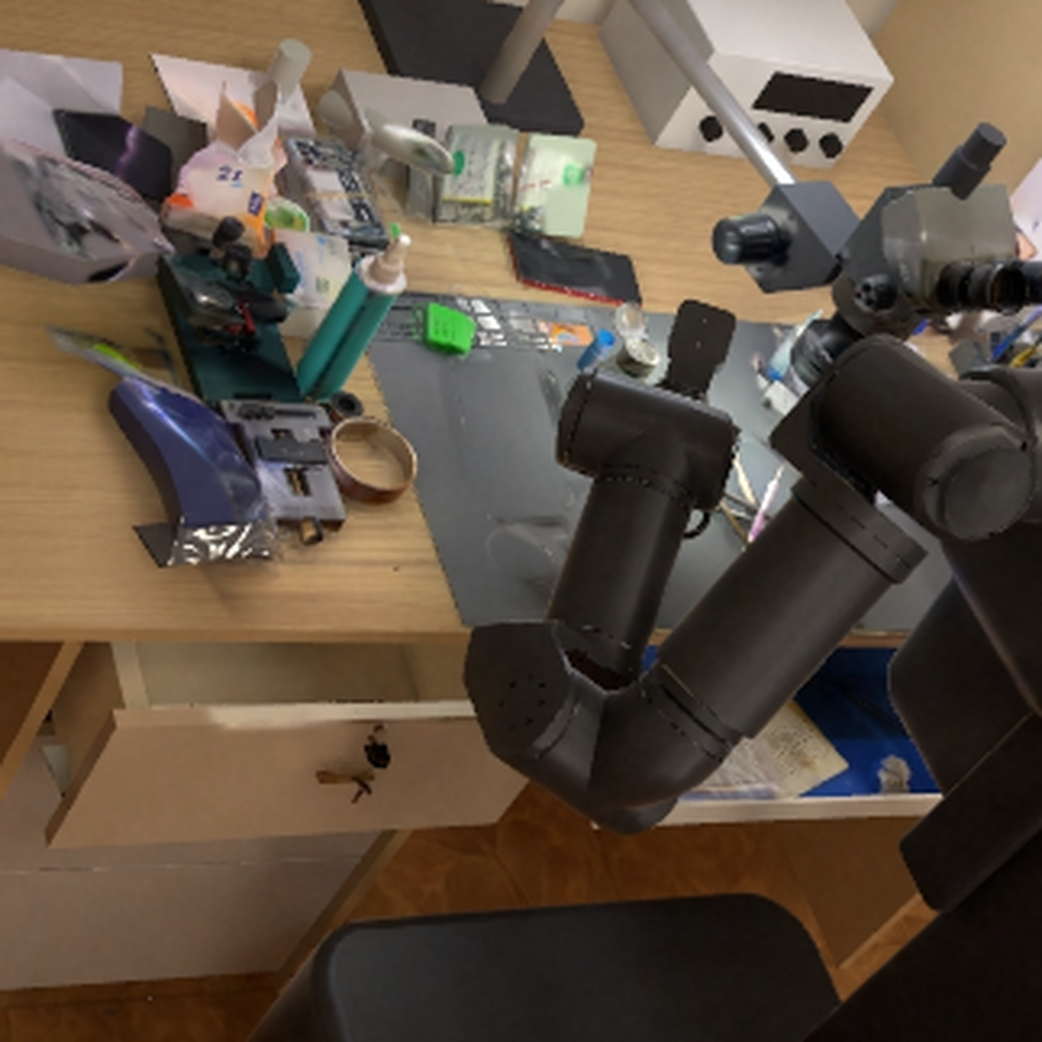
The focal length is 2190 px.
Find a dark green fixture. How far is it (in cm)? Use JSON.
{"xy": [224, 359], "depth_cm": 191.7}
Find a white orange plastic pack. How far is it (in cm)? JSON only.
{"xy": [256, 150], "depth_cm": 201.1}
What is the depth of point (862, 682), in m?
2.09
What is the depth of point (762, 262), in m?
2.01
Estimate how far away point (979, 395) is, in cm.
139.3
